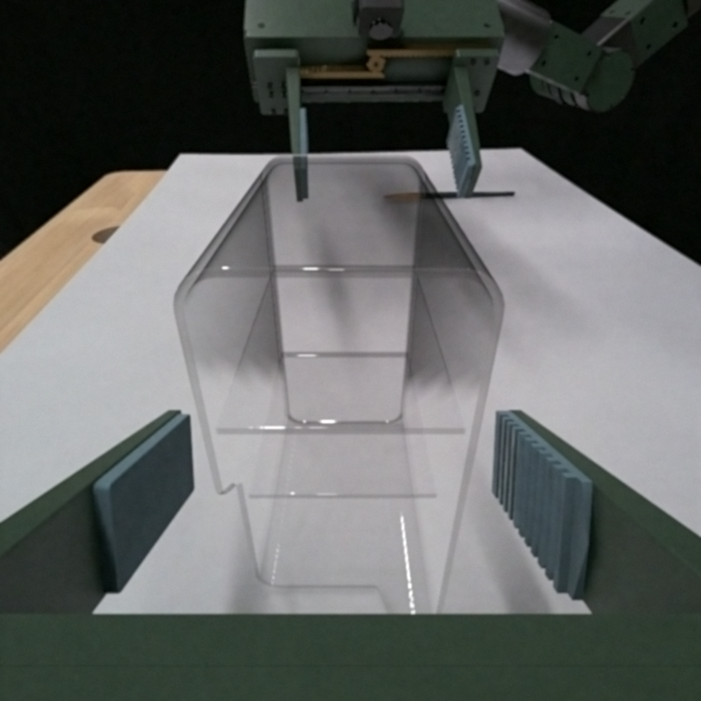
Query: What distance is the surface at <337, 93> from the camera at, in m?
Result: 0.308 meters
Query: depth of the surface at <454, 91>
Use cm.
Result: 28.7 centimeters
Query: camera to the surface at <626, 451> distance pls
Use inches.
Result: 8.8 inches
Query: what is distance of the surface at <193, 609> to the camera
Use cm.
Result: 16.3 centimeters
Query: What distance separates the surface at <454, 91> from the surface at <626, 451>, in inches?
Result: 8.7 inches
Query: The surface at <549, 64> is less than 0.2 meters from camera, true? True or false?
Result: false
